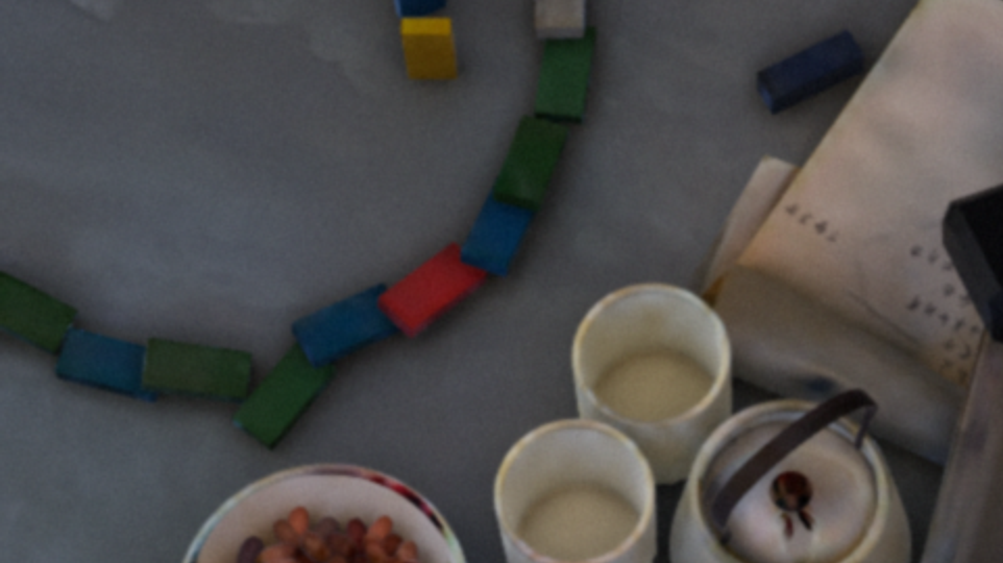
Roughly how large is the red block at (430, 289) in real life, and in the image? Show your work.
Real span ≈ 4.0 cm
Edges: (392, 319), (465, 264)
Span in the image = √((465 − 392)² + (319 − 264)²) = 91 px
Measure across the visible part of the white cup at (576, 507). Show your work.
Real span ≈ 6.4 cm
Edges: (494, 507), (654, 507)
Span in the image = 654 − 494 = 160 px
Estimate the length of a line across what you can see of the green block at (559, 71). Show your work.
Real span ≈ 2.2 cm
Edges: (540, 68), (589, 76)
Span in the image = √((589 − 540)² + (76 − 68)²) = 50 px
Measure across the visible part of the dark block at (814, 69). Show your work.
Real span ≈ 4.7 cm
Edges: (761, 96), (859, 48)
Span in the image = √((859 − 761)² + (96 − 48)²) = 109 px
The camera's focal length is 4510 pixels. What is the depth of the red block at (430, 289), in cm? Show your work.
Distance = focal length × real span ÷ span in the image = 4510 × 4.0 ÷ 91 = 198.2 cm
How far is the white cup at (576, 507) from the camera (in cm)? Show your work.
Distance = focal length × real span ÷ span in the image = 4510 × 6.4 ÷ 160 = 180.4 cm
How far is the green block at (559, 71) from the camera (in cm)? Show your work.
Distance = focal length × real span ÷ span in the image = 4510 × 2.2 ÷ 50 = 198.4 cm
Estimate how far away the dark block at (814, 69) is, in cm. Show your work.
Distance = focal length × real span ÷ span in the image = 4510 × 4.7 ÷ 109 = 194.5 cm
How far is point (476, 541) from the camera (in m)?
1.866
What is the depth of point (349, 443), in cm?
188.6
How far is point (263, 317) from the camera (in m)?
1.910
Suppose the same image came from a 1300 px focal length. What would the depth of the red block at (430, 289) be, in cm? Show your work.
Distance = focal length × real span ÷ span in the image = 1300 × 4.0 ÷ 91 = 57.1 cm
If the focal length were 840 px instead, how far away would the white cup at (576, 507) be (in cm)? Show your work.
Distance = focal length × real span ÷ span in the image = 840 × 6.4 ÷ 160 = 33.6 cm
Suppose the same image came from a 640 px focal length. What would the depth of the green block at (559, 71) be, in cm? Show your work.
Distance = focal length × real span ÷ span in the image = 640 × 2.2 ÷ 50 = 28.2 cm
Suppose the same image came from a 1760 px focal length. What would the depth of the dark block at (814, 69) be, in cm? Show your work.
Distance = focal length × real span ÷ span in the image = 1760 × 4.7 ÷ 109 = 75.9 cm
